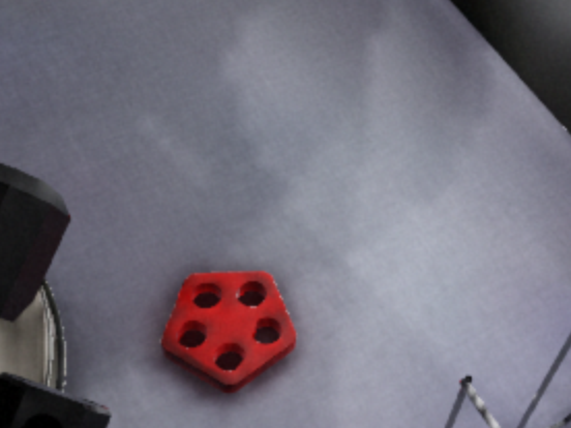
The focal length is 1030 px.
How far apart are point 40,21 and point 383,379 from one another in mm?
253

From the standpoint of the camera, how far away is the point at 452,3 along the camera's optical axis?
0.55 metres

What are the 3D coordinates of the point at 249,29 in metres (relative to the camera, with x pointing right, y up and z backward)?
(-0.019, 0.095, -0.533)

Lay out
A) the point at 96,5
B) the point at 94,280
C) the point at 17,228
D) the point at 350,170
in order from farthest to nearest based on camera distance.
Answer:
the point at 96,5, the point at 350,170, the point at 94,280, the point at 17,228

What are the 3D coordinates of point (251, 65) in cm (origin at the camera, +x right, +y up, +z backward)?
(-1.7, 7.5, -51.9)

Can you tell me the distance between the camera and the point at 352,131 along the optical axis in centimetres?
49.9

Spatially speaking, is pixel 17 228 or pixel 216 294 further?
pixel 216 294

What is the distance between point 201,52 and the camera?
0.52 metres

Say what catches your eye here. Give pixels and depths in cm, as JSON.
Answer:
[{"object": "red pentagon block", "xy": [224, 329], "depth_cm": 42.7}]

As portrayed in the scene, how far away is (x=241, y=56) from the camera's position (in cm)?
52.2

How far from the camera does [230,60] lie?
520 mm

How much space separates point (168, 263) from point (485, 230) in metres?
0.14

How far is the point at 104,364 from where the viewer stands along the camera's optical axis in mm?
426

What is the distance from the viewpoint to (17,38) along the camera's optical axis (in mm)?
522

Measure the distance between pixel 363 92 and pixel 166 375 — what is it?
0.17 metres

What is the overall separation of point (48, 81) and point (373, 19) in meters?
0.17

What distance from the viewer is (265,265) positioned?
454 millimetres

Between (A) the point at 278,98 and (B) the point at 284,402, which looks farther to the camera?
(A) the point at 278,98
